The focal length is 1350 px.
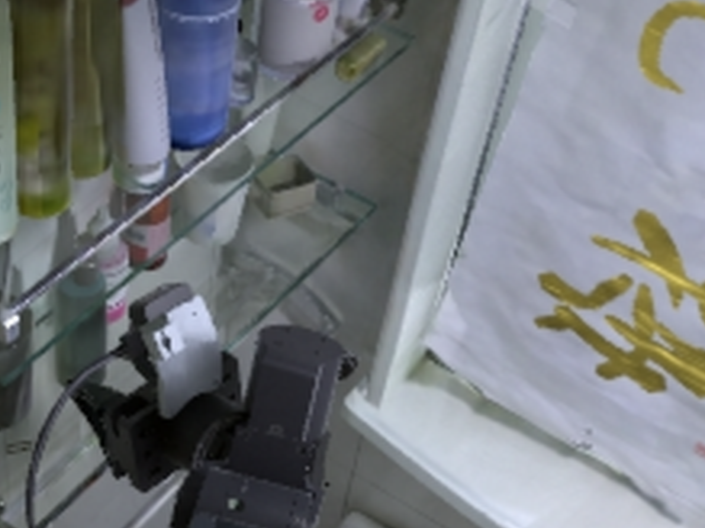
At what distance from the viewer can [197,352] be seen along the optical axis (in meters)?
0.910

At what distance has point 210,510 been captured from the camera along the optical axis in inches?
31.45

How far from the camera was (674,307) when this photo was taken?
1.104m

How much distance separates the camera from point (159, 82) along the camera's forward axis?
0.875m

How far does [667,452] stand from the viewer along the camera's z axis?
1197 millimetres

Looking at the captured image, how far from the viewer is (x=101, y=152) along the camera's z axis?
91.9cm

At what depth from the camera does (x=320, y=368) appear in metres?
0.839

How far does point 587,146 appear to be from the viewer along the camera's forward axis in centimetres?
106.3

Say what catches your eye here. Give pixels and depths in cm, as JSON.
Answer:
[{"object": "white tub", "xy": [291, 53], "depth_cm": 102.3}]
